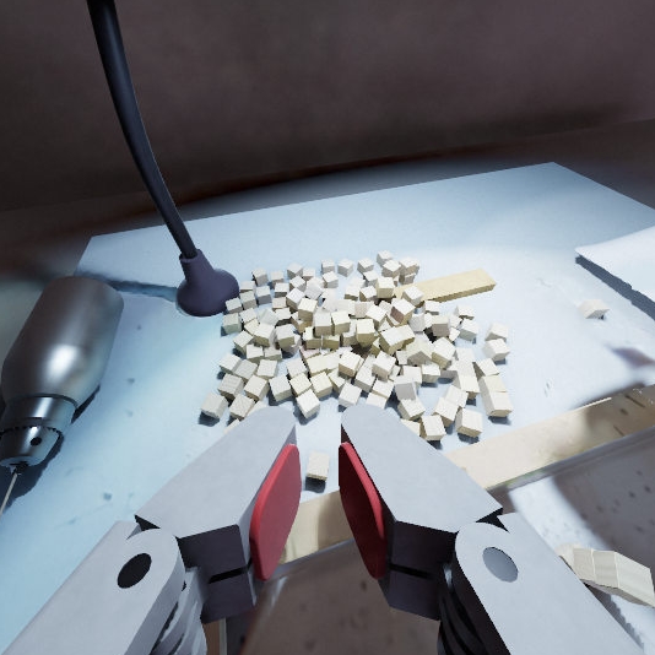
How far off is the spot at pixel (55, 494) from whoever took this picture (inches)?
Around 5.1 inches
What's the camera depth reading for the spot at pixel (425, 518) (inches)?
Around 2.6 inches
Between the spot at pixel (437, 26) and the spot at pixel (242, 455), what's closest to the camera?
The spot at pixel (242, 455)
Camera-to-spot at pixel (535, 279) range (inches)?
Around 8.9 inches
